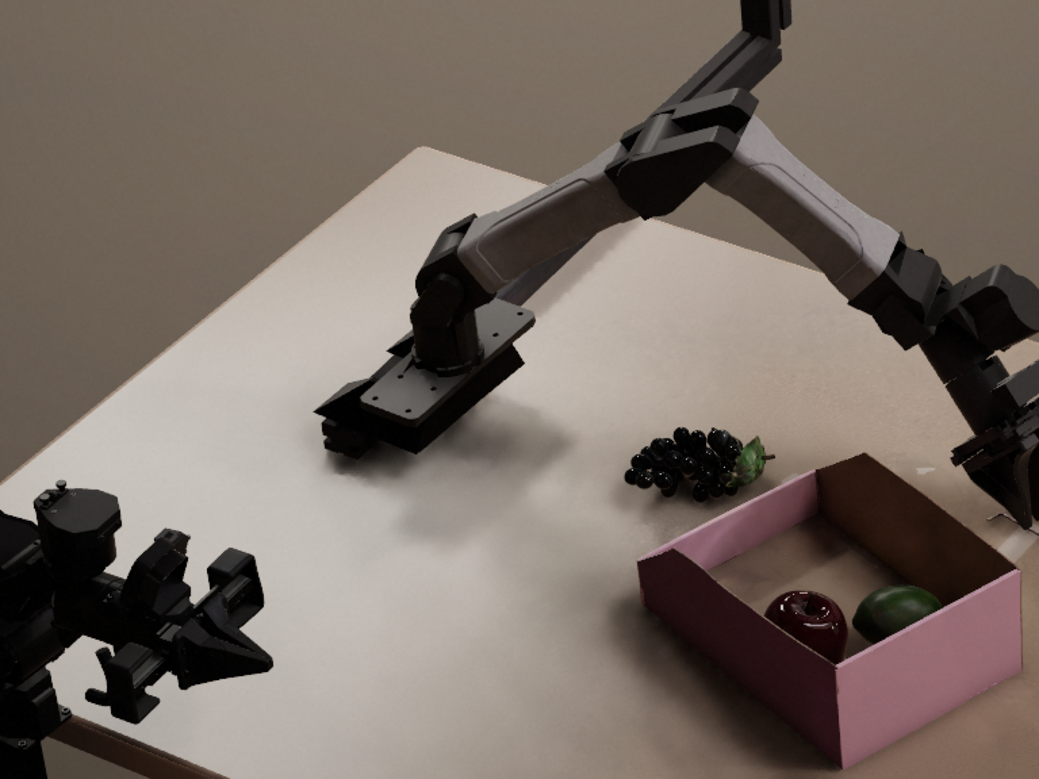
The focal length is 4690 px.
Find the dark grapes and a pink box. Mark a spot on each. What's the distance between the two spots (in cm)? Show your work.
Dark grapes: pixel (663, 468), depth ≈ 445.4 cm
Pink box: pixel (836, 556), depth ≈ 437.5 cm
Difference in the image plane ≈ 18.1 cm
Depth difference = 445.4 - 437.5 = 7.9 cm
Straight-line distance = sqrt(difference in the image plane^2 + depth difference^2) = sqrt(18.1^2 + 7.9^2) = 19.7 cm
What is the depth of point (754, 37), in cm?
505.7
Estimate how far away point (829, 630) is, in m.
4.180
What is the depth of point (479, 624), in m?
4.340
